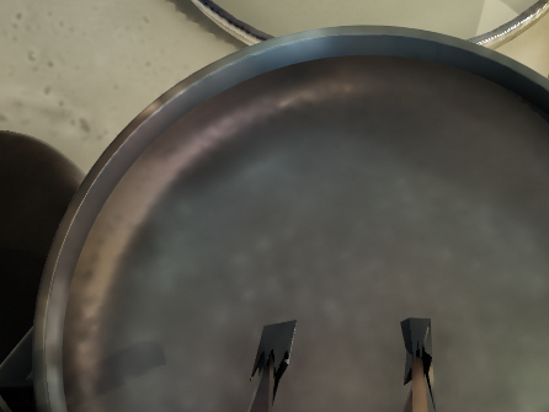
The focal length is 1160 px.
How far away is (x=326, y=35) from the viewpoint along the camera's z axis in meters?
0.14

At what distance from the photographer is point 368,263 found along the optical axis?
138 millimetres

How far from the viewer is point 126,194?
14.4 centimetres

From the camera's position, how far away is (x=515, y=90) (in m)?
0.14

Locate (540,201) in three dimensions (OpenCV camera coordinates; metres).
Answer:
(0.032, -0.001, 0.138)

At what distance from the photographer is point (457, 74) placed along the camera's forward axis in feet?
0.47

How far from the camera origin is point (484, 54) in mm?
141

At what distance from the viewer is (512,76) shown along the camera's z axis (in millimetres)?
141

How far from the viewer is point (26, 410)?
134 mm

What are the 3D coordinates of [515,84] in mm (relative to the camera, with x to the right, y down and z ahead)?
(30, -15, 142)

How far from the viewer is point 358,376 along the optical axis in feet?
0.44

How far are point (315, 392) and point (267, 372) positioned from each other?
0.04 metres

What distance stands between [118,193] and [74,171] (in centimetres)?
21.8

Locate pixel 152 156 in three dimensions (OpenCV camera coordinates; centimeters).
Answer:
(-1.5, -0.6, 14.5)
